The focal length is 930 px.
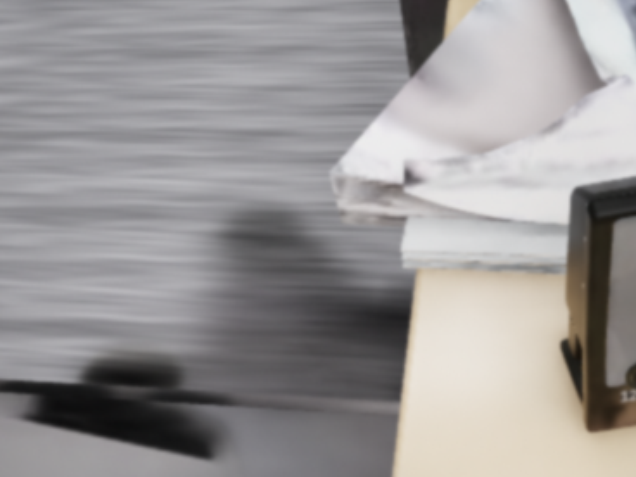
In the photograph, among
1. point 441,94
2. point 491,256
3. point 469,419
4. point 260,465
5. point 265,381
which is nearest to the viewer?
point 469,419

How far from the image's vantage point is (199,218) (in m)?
2.097

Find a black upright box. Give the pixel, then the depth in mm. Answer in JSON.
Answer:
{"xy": [617, 253], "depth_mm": 427}

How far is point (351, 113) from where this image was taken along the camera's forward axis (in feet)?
7.350

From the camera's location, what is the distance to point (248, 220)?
2.068m

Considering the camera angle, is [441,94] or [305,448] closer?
[441,94]

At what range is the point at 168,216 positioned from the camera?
2.118m

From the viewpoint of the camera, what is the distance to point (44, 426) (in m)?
1.805

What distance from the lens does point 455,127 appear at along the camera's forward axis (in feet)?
2.101

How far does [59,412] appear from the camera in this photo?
1.819 meters

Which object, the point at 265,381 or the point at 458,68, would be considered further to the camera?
the point at 265,381

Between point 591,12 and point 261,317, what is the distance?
1294mm

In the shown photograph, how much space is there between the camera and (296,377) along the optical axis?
177.2 centimetres

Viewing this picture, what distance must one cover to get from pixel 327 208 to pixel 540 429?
153.3cm

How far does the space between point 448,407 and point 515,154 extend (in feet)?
0.525

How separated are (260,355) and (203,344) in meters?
0.123

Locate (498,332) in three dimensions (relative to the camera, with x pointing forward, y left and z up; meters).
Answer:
(0.578, -0.113, -0.059)

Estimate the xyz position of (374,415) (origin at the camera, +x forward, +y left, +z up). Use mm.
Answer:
(1687, -102, -323)
